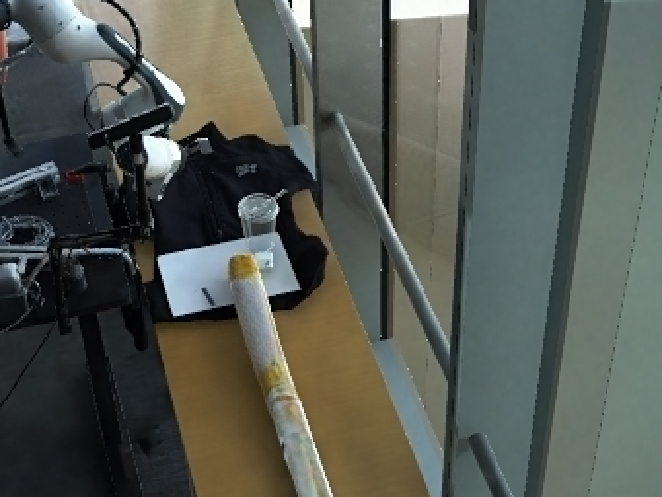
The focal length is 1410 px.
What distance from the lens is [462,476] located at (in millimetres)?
2841

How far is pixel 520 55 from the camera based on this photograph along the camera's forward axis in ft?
6.962

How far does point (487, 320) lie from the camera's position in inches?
99.50

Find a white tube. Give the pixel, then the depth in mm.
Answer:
[257, 305], 3129 mm

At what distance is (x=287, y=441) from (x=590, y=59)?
1109 millimetres

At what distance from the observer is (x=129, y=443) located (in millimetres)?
3833

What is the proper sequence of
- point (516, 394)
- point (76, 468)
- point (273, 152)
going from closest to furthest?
point (516, 394)
point (273, 152)
point (76, 468)

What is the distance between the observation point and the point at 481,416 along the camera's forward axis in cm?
271.9

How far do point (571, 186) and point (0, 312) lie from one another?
130.7 centimetres

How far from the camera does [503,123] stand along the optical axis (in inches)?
86.93

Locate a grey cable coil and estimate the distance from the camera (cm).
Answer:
(18, 221), 322.1 cm

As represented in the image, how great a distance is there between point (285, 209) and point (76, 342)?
3.501ft

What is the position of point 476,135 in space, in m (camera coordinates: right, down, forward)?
(0.225, -0.176, 2.214)

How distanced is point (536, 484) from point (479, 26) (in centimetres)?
118.7

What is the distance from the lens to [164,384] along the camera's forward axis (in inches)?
158.85

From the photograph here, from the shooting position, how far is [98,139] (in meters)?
2.662

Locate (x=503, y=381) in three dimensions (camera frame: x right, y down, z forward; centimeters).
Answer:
(32.0, 24.7, 266.1)

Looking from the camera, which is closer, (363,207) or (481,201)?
(481,201)

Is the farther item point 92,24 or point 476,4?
point 92,24
